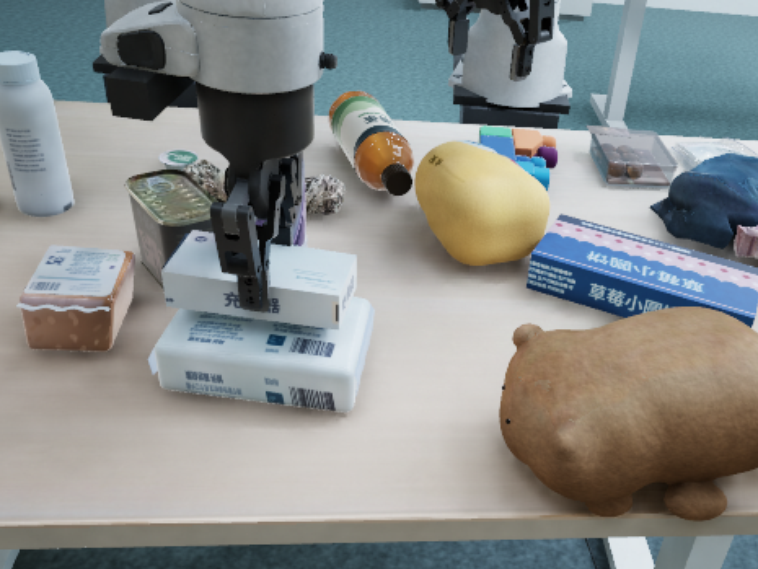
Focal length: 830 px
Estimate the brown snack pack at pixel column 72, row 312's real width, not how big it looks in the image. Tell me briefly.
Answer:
Around 8.6 cm, I'd say.
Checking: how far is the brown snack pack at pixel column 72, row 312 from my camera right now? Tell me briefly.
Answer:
63.9 cm, roughly.
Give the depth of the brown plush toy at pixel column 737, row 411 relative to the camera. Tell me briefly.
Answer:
Maybe 55.2 cm.
